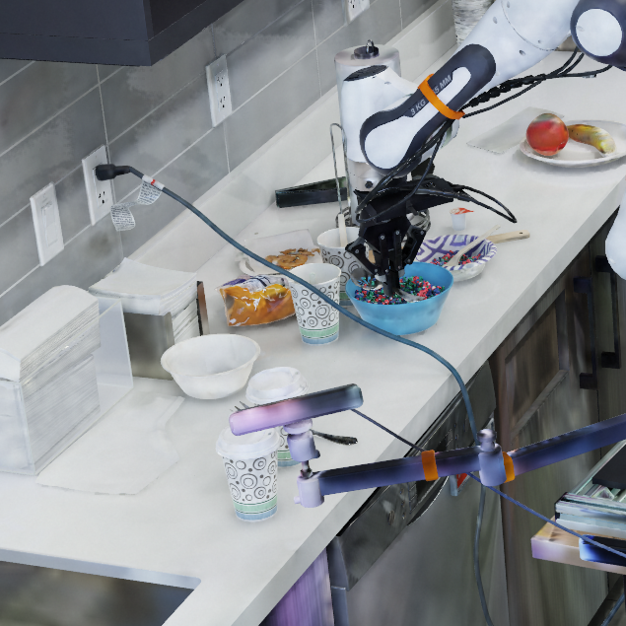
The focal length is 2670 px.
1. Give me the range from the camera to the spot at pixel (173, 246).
Roughly 4.5 metres
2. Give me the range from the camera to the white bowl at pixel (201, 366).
Roughly 4.2 metres
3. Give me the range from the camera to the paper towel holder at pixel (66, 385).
Roughly 4.0 metres
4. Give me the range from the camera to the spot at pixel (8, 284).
Roughly 4.1 metres
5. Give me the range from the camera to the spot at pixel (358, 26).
Roughly 5.2 metres
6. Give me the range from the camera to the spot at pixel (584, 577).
Roughly 4.9 metres
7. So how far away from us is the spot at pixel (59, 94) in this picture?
Roughly 4.2 metres
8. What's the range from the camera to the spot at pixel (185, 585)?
Roughly 3.6 metres
